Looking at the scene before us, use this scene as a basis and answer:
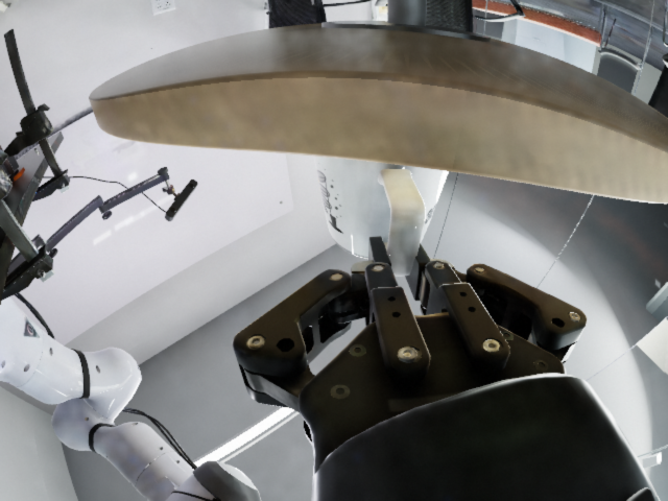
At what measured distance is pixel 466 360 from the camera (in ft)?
0.250

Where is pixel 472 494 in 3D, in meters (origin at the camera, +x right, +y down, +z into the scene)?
(0.017, 0.031, 0.025)

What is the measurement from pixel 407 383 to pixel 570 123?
8.9 centimetres

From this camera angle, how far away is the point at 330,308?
12.4cm

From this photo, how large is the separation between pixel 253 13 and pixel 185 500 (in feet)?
6.244

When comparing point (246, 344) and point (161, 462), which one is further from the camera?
point (161, 462)

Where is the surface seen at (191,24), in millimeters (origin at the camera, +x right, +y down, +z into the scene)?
(-722, -1144, 1038)

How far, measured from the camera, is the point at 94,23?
0.709 m

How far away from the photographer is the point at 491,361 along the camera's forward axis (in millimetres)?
67

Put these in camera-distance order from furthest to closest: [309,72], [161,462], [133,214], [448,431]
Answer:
[133,214] > [161,462] > [309,72] > [448,431]

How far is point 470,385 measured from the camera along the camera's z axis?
0.067 meters

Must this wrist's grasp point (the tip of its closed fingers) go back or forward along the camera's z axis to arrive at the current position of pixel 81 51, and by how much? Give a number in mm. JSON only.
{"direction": "forward", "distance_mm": 581}

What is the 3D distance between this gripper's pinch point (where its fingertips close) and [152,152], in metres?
1.609

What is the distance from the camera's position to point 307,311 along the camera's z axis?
10.1 centimetres

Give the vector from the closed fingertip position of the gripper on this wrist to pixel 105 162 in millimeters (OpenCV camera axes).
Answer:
(-1216, -458, 968)

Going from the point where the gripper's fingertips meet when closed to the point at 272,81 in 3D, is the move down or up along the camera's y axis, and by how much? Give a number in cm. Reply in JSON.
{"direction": "up", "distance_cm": 5.0}

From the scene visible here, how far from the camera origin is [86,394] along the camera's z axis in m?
0.317

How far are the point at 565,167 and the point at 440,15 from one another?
1.533m

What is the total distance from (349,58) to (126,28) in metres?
1.580

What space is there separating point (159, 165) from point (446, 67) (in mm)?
1688

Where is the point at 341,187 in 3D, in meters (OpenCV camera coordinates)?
(0.004, -0.036, 0.162)

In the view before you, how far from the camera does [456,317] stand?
0.087m

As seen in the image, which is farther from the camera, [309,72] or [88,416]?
[88,416]

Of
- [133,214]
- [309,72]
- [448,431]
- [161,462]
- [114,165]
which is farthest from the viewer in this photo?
[133,214]

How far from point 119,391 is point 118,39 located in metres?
1.474

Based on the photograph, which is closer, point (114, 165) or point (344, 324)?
point (344, 324)

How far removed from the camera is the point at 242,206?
1.927 metres
